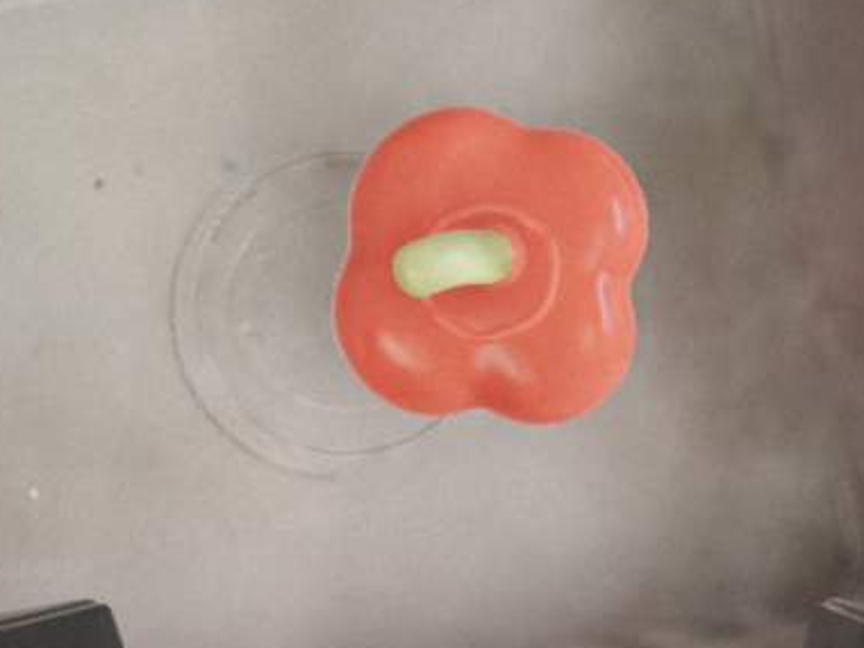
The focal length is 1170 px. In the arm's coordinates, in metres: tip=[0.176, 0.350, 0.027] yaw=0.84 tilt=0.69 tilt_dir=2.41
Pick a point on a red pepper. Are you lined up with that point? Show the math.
Red pepper: at (526, 269)
Going straight down, the gripper lands at: (502, 543)
Gap right in the image ≈ 0.005 m
Gap up in the image ≈ 0.044 m
Image right, in the arm's axes = (cos(yaw), sin(yaw)) = (cos(0.84), sin(0.84)) = (0.667, 0.745)
Image up, in the arm's axes = (-sin(yaw), cos(yaw)) = (-0.745, 0.667)
Move = gap right × image right + gap up × image up = 0.005 × (0.667, 0.745) + 0.044 × (-0.745, 0.667) = (-0.029, 0.033) m
Target = tip + move = (0.176, 0.350) + (-0.029, 0.033) = (0.147, 0.383) m
Length of the move = √((-0.029)² + 0.033²) = 0.044 m
Lined up (within 0.02 m)? 0.044 ≥ 0.02, so no
